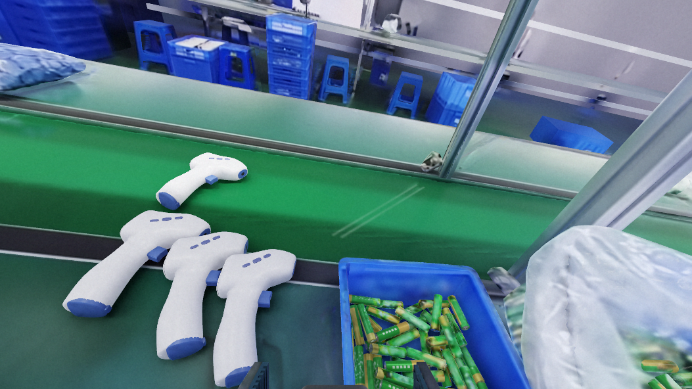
Estimate how far from the lens the white thermometer at x=145, y=235 is. I need it in cm. Digits only. 32.2
From where this photo was taken, how far away is the spot at pixel x=305, y=186 (cm)? Digits only. 54.1
Depth estimate for the blue battery bin at x=355, y=276, please. I need it in cm. Digits only. 30.1
The spot at pixel x=407, y=284 closer than the spot at pixel x=365, y=177? yep
How far does the spot at pixel x=62, y=136 lie from the point of view of this shot (cm)? Digits only. 53.1
Which is nearer to the camera, would you say: the spot at pixel x=571, y=335 or the spot at pixel x=530, y=193? spot at pixel x=571, y=335
What is the depth value of the spot at pixel x=436, y=273 (cm)? Digits only. 30.7
